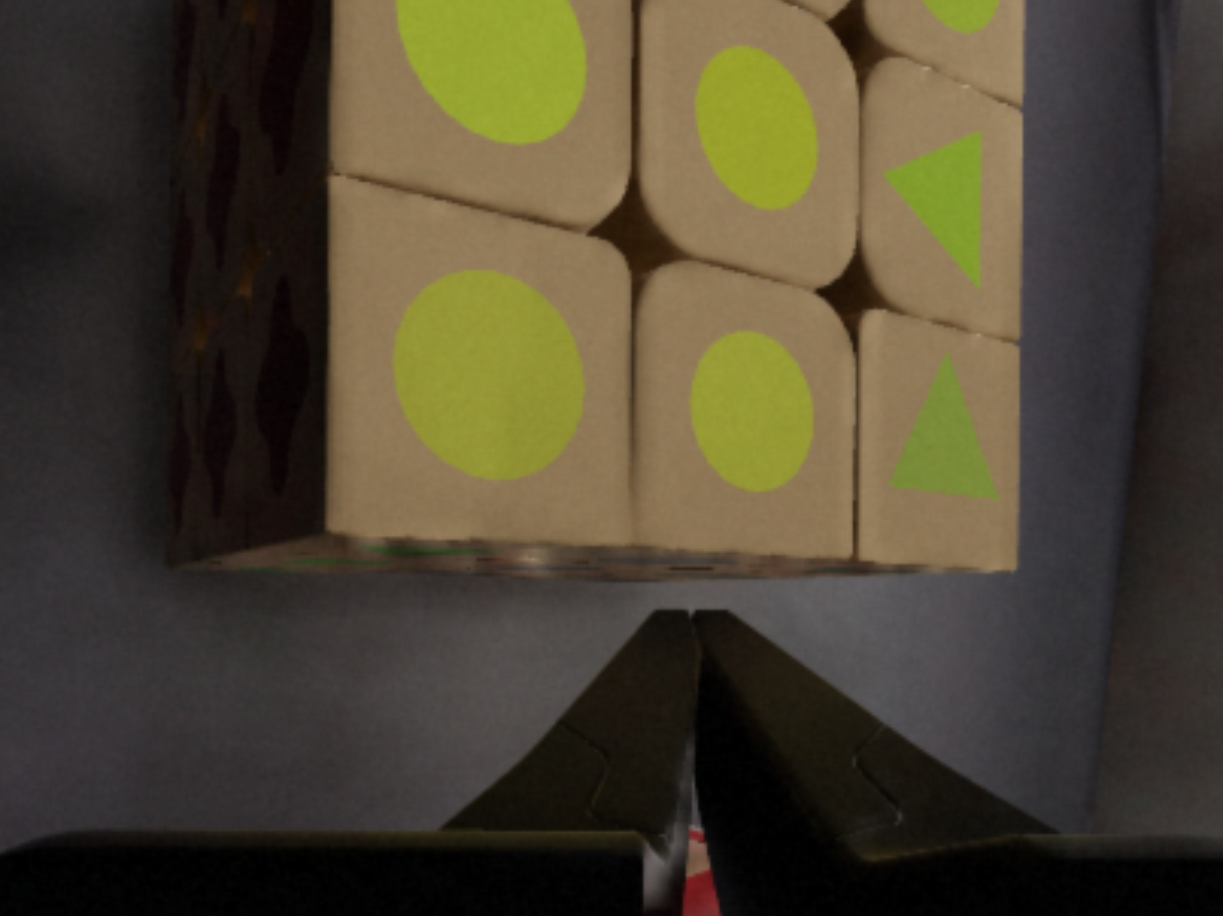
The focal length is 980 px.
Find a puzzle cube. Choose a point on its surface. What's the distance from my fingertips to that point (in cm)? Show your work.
Where the fingertips would meet: pixel (688, 654), depth ≈ 11.3 cm
Puzzle cube: pixel (426, 180), depth ≈ 8.2 cm
Forward = object depth - fingertip depth = 8.2 - 11.3 = -3.1 cm
Right of the fingertips ≈ -2.4 cm
Down from the fingertips ≈ -4.1 cm
Straight-line distance = √(forward² + right² + down²) = √((-3.1)² + (-2.4)² + (-4.1)²) = 5.7 cm
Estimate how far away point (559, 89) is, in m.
0.09
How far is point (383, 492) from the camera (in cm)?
8.0
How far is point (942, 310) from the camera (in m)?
0.12
